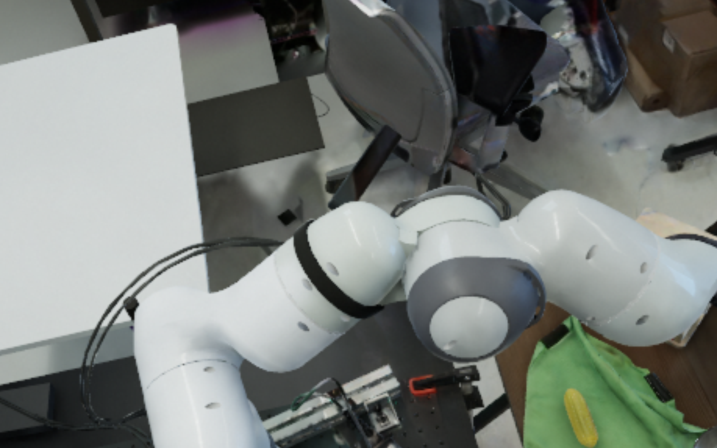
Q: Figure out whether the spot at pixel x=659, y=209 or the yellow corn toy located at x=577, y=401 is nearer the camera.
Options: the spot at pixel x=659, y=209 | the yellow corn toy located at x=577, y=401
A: the yellow corn toy located at x=577, y=401
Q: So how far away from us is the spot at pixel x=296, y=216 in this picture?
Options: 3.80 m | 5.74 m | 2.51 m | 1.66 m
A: 2.51 m
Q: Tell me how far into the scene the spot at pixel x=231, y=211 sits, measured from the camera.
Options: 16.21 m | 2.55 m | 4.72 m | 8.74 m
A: 2.55 m
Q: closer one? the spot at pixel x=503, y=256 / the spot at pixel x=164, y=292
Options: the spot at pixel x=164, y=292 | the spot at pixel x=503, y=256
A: the spot at pixel x=503, y=256
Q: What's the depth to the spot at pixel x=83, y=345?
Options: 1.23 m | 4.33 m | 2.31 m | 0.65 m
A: 2.31 m
